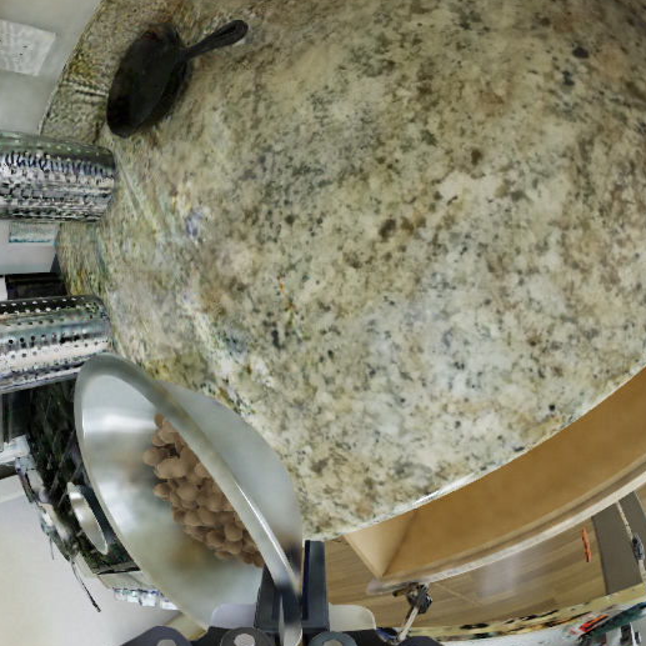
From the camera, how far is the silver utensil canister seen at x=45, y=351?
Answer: It's 41.7 cm away.
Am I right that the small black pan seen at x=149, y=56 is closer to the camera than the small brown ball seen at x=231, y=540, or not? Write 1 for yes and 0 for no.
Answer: 0
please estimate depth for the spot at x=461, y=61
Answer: Depth: 18.7 cm.
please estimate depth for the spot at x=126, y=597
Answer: Depth: 60.3 cm.
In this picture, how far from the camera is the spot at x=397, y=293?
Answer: It's 23.6 cm away.
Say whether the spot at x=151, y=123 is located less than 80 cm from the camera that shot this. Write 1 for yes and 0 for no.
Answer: 1
